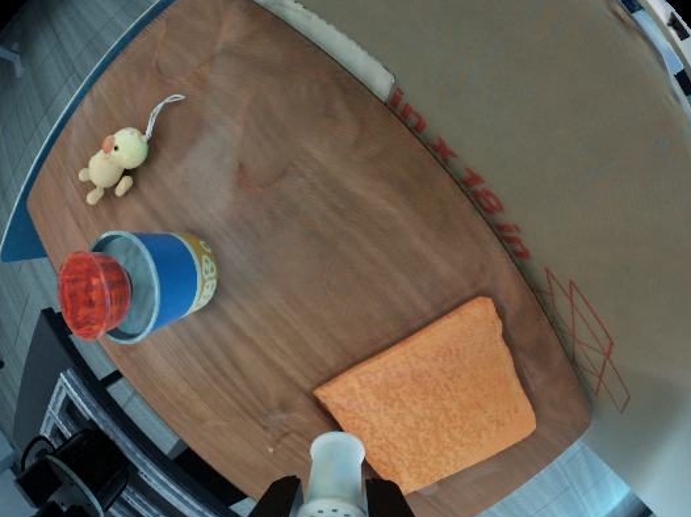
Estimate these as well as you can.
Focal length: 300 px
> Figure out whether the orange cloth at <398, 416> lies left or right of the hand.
From what I can see, right.
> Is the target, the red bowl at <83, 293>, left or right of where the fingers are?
Easy: left.
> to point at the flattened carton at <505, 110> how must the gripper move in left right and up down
Approximately 7.5 cm to the right and 17.1 cm up.
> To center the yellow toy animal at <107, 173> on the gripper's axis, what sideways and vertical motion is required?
I'd say 18.6 cm to the left and 17.6 cm up.
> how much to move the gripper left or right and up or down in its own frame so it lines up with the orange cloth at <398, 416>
Aligning the claw with the orange cloth at <398, 416> in gripper coordinates takes 4.7 cm to the right and 2.1 cm down.
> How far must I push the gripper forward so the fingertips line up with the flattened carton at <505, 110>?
1.2 cm from the fingertips.
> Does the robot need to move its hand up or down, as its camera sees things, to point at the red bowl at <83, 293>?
Up, toward the red bowl at <83, 293>.
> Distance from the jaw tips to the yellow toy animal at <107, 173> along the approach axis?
About 8.5 cm along the axis.
